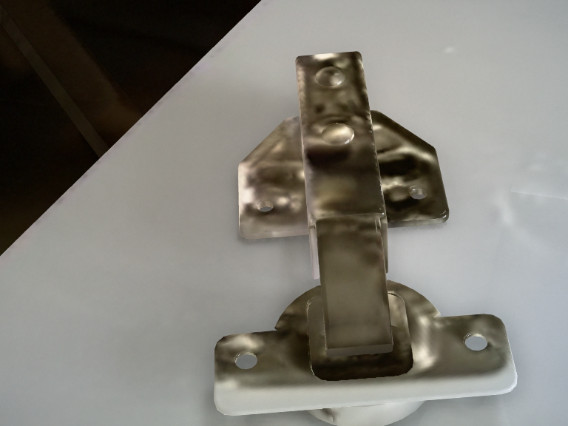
Looking through the camera, pixel x=200, y=351 is about 26 centimeters away.
Measured from the camera, the silver hinge at x=353, y=328 is 25 centimeters away.
The range from the camera to pixel x=69, y=323 is 27 centimeters.
Between pixel x=349, y=270 and pixel x=401, y=2, the nearer to the camera turns out to be pixel x=349, y=270.
From where the picture was taken, pixel x=271, y=367 is about 24 centimeters away.
Taking depth into account, pixel x=213, y=281 and pixel x=349, y=270 are 4 centimeters apart.
Pixel x=495, y=225 is at a depth of 29 centimeters.
From the lens, pixel x=213, y=281 is about 28 centimeters away.
